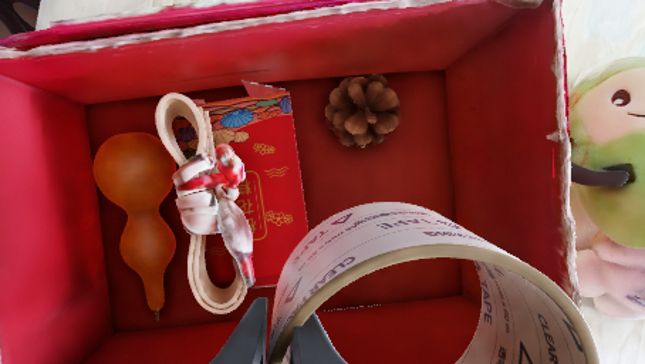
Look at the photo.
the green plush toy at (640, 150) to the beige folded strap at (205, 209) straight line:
0.246 m
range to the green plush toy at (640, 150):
0.241 m
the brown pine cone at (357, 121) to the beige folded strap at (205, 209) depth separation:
0.058 m
